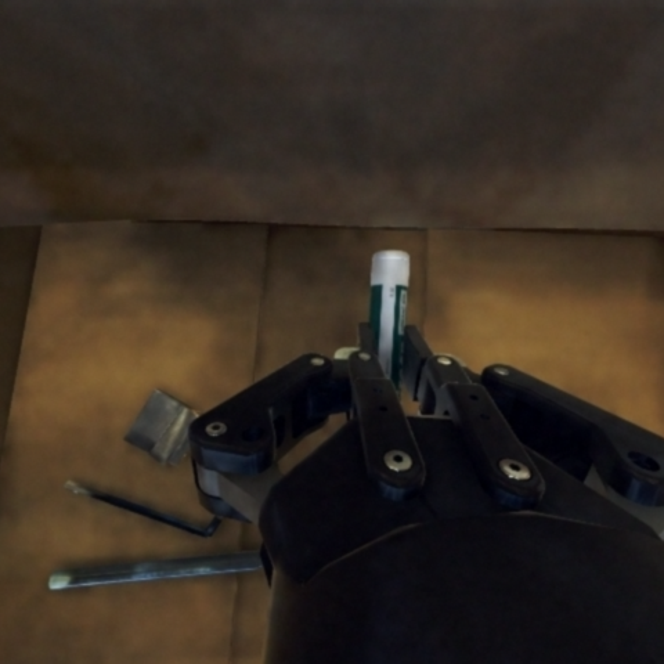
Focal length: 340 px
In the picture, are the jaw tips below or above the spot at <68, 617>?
In the picture, the jaw tips are above the spot at <68, 617>.
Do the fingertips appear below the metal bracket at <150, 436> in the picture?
No.
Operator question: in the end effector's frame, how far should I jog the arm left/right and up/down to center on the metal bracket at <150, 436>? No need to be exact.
Move the gripper 6in left and 3in down.
